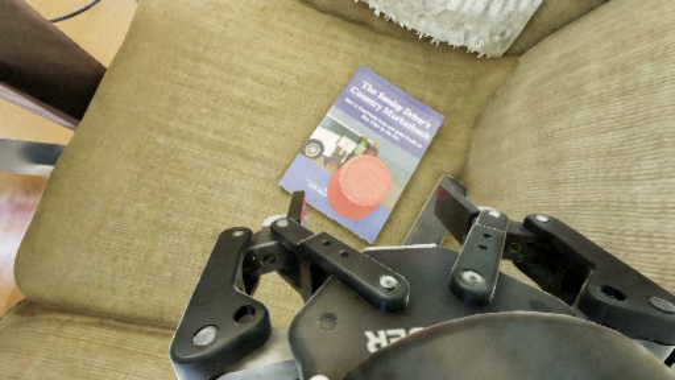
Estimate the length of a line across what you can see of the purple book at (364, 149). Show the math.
Actual size ~ 22.7 cm
Edge pixels: (324, 215), (402, 91)
Size in the image = sqrt((402 - 324)**2 + (215 - 91)**2) = 146 px
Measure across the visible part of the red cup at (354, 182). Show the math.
Actual size ~ 5.7 cm
Edge pixels: (340, 168), (377, 205)
Size in the image = sqrt((377 - 340)**2 + (205 - 168)**2) = 52 px
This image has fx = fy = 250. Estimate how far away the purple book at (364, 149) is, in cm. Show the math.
Distance = focal length * actual size / size in the image = 250 * 22.7 / 146 = 38.9 cm
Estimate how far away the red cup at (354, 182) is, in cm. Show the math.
Distance = focal length * actual size / size in the image = 250 * 5.7 / 52 = 27.4 cm
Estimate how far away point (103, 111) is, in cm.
33.0
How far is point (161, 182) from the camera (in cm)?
31.9
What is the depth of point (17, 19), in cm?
27.9
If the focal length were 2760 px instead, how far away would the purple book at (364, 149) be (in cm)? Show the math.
Distance = focal length * actual size / size in the image = 2760 * 22.7 / 146 = 429.1 cm
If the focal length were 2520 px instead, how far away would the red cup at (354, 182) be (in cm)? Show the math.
Distance = focal length * actual size / size in the image = 2520 * 5.7 / 52 = 276.2 cm
